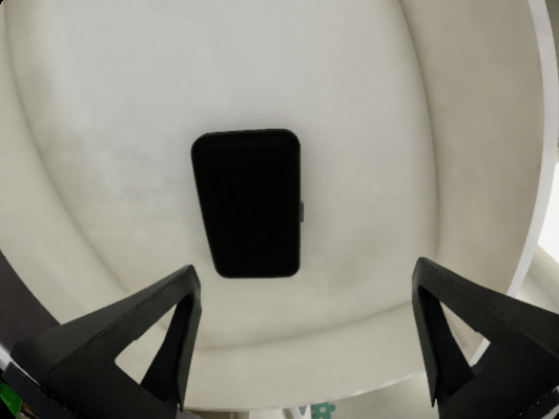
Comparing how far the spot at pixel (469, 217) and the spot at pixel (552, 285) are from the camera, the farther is the spot at pixel (552, 285).
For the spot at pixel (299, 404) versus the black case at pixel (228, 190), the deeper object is the spot at pixel (299, 404).
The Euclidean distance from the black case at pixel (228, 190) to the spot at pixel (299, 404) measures 8.3 in.
